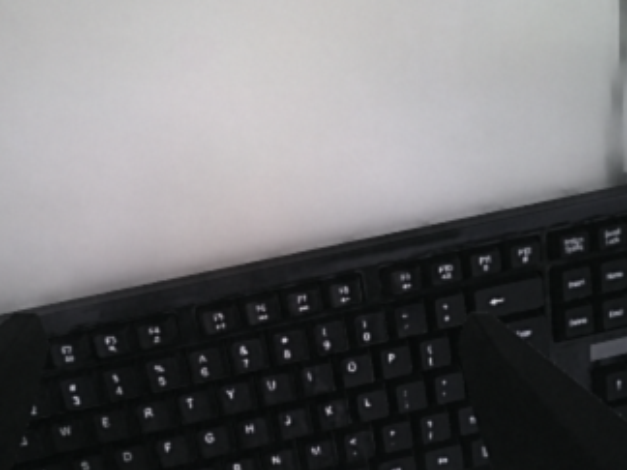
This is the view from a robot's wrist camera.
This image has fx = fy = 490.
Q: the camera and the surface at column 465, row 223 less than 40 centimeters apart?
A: yes
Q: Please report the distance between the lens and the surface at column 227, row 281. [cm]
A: 21.4 centimeters
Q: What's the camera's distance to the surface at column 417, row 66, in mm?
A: 243 millimeters
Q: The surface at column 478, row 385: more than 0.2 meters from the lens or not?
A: no
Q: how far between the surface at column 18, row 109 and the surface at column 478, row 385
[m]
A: 0.217 meters
